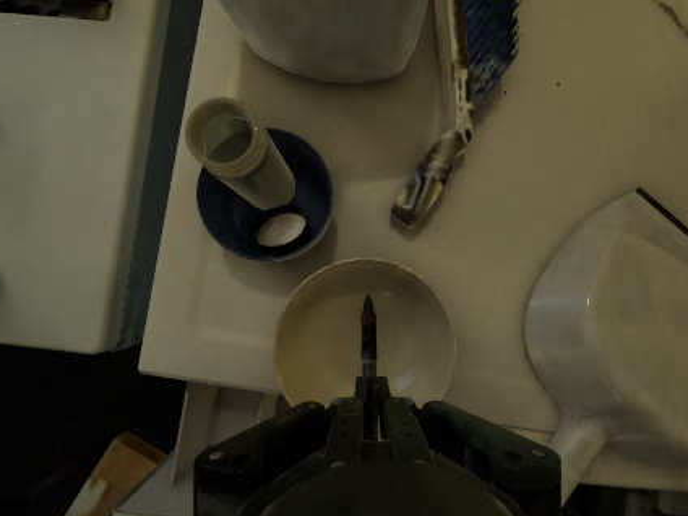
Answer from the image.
Pick the nearer of the translucent jar at (270, 182) and the blue brush at (463, 41). Return JSON.
Answer:
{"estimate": "translucent jar"}
Pick the nearer of the jar lid at (281, 234) and pixel (137, 234). Return JSON.
Answer:
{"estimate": "jar lid at (281, 234)"}
Pick the nearer of the white dustpan at (679, 325) and pixel (44, 425). Return JSON.
Answer:
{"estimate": "white dustpan at (679, 325)"}
Pick the nearer of pixel (421, 166) and pixel (20, 370). Return JSON.
Answer:
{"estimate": "pixel (421, 166)"}
Pick the nearer of pixel (312, 195) and pixel (30, 479). Return JSON.
Answer:
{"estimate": "pixel (312, 195)"}
Any idea how far pixel (312, 195) is from the blue brush at (463, 41), in cm? Round it. Return JSON.
Answer:
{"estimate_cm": 19}
